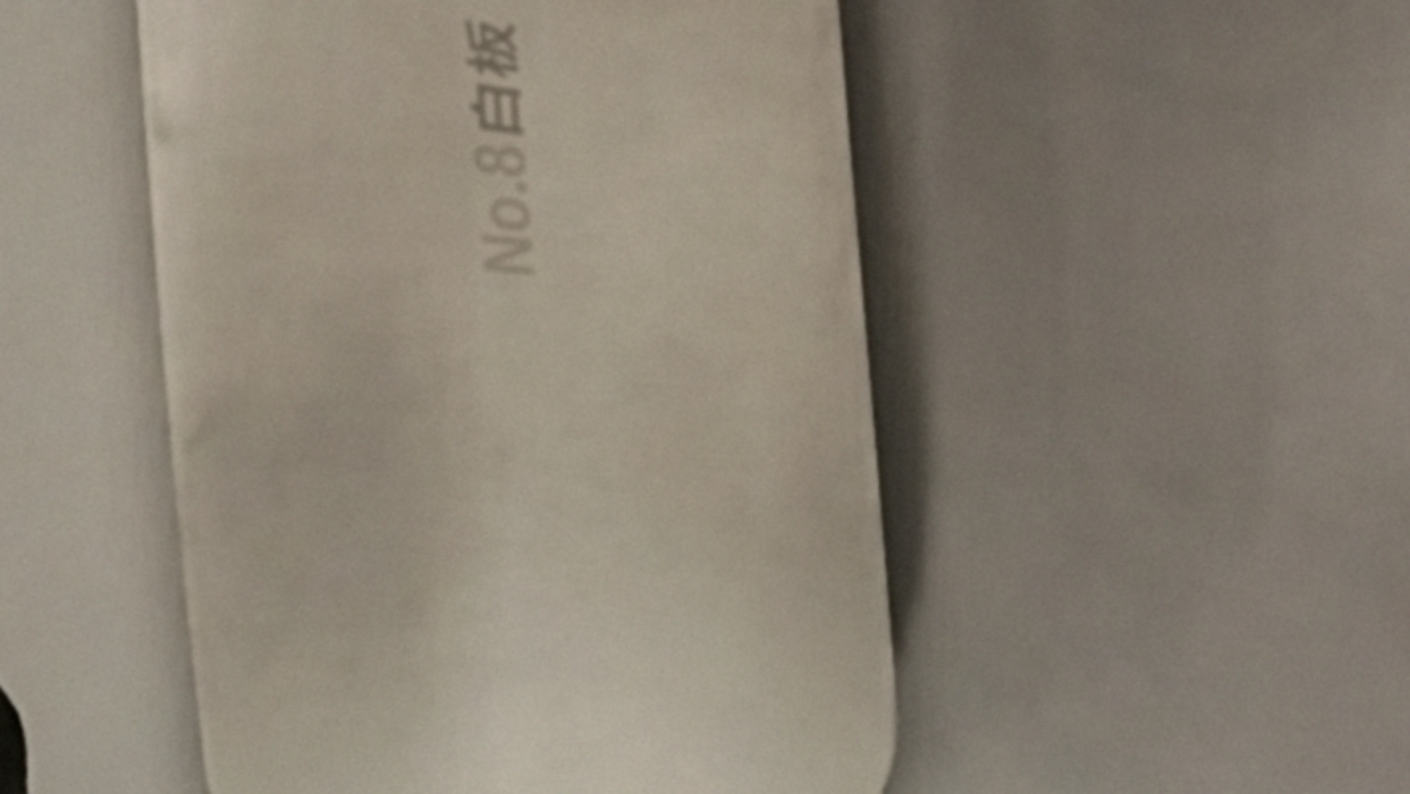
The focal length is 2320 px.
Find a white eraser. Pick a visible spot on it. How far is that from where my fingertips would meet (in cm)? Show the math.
Where the fingertips would meet: pixel (956, 770), depth ≈ 12.8 cm
White eraser: pixel (417, 540), depth ≈ 19.6 cm
Ahead = object depth - fingertip depth = 19.6 - 12.8 = 6.8 cm
Right of the fingertips ≈ -4.4 cm
Down from the fingertips ≈ -1.2 cm
Straight-line distance = √(ahead² + right² + down²) = √(6.8² + (-4.4)² + (-1.2)²) = 8.2 cm
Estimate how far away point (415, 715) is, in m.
0.20
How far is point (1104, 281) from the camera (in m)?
0.23
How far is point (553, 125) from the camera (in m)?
0.20
